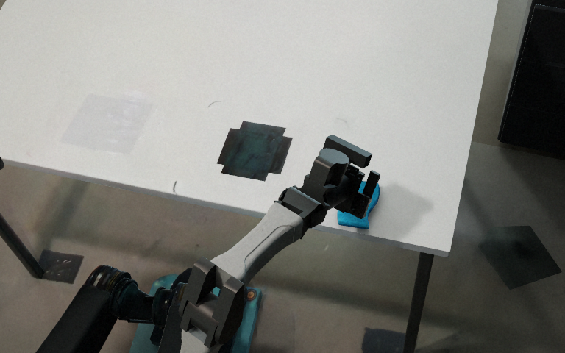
<question>Tell me the distance from the viewpoint to the spot at pixel [471, 158]. Use centimeters. Roughly is fine. Leave out the unit.</question>
<answer>264</answer>
<question>Tell me how far into the scene the spot at pixel [554, 318] sits, measured from the camera. Use centimeters. Roughly is fine. Leave out the unit.</question>
<answer>231</answer>
<question>How distant is the spot at pixel [420, 245] from the spot at pixel [502, 145] in centimeters? Roughly is fine. Leave out the unit.</question>
<answer>115</answer>
<question>Find the depth of the spot at pixel [249, 158]. Use centimeters. Roughly is fine. Leave out the unit.</question>
<answer>179</answer>
<question>How far away from the viewer does the spot at pixel [515, 98] sit in centimeters? Roughly is fine. Leave out the unit.</question>
<answer>243</answer>
<question>How far does the camera sit from the spot at pixel [420, 245] in centimeters? Roughly is fine. Leave out the unit.</question>
<answer>163</answer>
